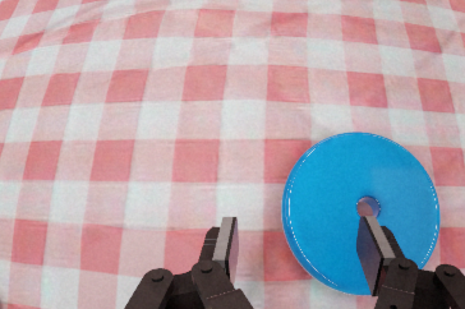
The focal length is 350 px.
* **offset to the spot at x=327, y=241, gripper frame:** Right by 2.0 cm; down by 2.2 cm; forward by 2.4 cm
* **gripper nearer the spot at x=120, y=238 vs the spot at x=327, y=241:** The spot at x=327, y=241
